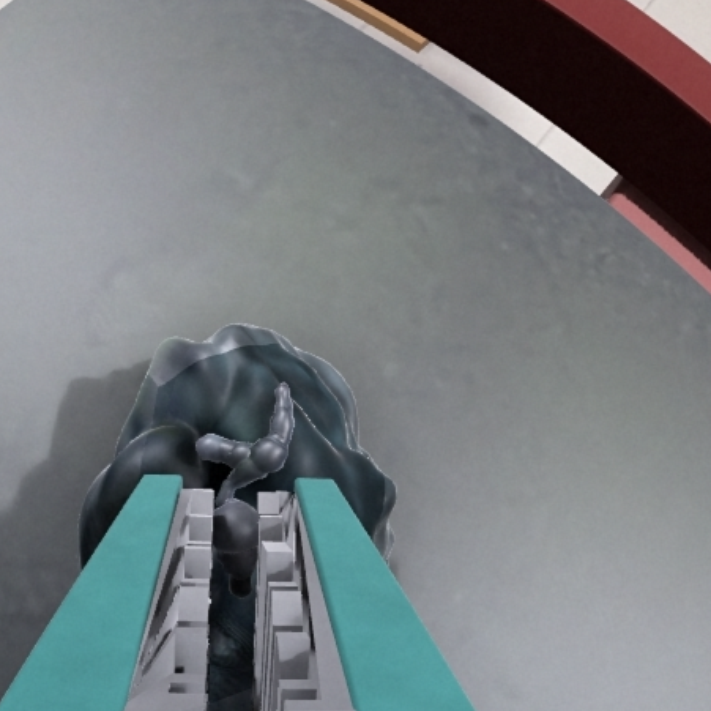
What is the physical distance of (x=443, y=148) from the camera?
191 mm

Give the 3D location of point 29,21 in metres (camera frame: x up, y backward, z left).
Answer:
(0.098, -0.185, 0.085)

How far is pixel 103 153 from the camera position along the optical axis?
17.1 centimetres

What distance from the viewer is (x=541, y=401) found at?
0.169 meters

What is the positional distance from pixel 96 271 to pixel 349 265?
0.184ft

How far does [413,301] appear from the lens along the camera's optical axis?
0.171m

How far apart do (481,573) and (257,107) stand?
0.403 ft

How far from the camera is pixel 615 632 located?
152mm

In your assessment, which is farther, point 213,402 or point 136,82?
point 136,82

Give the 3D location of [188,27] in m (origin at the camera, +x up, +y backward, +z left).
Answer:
(0.092, -0.192, 0.042)

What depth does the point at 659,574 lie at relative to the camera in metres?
0.160

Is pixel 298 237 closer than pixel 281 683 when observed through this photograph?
No

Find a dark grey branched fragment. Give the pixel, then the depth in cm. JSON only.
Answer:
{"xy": [249, 462], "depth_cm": 10.2}

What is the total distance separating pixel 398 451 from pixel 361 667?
118mm

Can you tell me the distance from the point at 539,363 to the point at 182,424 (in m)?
0.092

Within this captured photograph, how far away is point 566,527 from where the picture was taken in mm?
159

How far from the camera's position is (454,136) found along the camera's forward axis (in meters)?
0.194

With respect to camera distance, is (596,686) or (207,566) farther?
(596,686)
